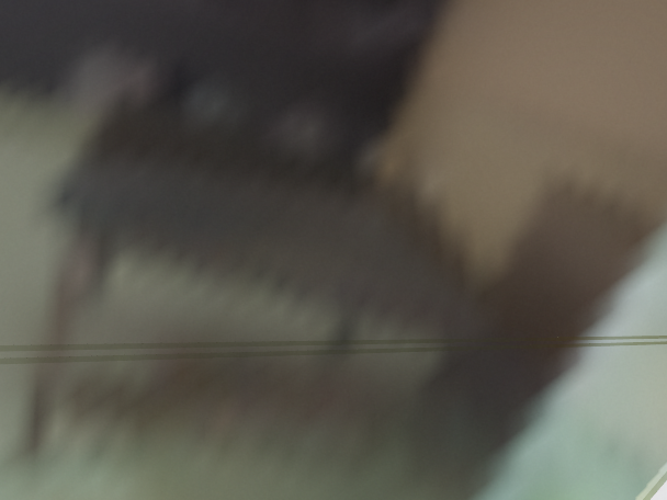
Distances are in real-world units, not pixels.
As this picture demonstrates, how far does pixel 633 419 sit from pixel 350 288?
37.2cm

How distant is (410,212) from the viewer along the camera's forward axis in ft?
0.84

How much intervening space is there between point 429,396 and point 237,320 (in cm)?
14.7

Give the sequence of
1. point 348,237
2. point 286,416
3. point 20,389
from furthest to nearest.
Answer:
point 286,416
point 348,237
point 20,389

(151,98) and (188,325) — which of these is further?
(188,325)

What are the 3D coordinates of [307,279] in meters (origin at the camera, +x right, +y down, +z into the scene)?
(-0.011, 0.012, 0.249)

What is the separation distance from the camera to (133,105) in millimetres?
175

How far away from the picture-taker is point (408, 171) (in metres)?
0.24

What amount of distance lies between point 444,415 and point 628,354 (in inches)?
6.40

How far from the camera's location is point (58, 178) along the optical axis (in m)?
0.18

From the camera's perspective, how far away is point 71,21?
155mm

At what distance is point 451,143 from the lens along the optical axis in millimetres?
245

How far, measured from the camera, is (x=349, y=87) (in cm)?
20.7

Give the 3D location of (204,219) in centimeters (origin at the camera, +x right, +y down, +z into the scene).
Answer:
(-4.4, -1.0, 20.9)

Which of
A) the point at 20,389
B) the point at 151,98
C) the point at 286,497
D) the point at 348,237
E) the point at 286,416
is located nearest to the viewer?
the point at 151,98

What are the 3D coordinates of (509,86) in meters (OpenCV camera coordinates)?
(0.069, -0.065, 0.243)

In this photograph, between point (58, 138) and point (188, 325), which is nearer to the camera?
point (58, 138)

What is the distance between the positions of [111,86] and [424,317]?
0.615 ft

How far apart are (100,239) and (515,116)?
16.9 cm

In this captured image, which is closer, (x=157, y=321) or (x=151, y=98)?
(x=151, y=98)

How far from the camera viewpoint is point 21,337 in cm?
20.0

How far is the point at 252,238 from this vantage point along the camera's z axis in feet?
0.73

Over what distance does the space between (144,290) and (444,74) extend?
133 mm
